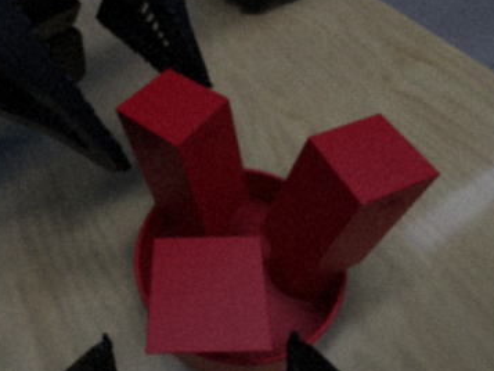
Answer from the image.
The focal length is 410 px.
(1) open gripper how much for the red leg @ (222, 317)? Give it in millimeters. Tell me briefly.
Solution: The span of the red leg @ (222, 317) from edge to edge is 35 mm.
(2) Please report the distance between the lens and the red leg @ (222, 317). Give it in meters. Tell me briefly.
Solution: Seen from the camera, the red leg @ (222, 317) lies at a depth of 0.119 m.
